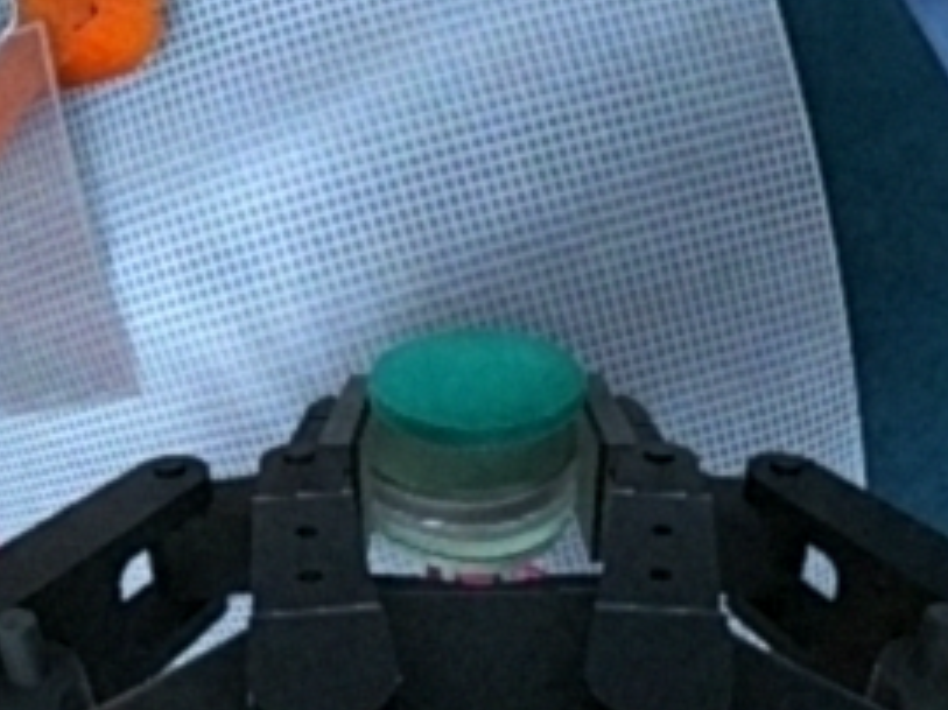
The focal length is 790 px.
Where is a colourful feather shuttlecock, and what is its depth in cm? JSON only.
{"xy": [494, 403], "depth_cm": 12.3}
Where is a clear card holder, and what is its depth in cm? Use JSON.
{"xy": [26, 187], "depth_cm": 16.0}
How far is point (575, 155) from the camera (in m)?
0.164
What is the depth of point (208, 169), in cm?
16.4
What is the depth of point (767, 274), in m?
0.168
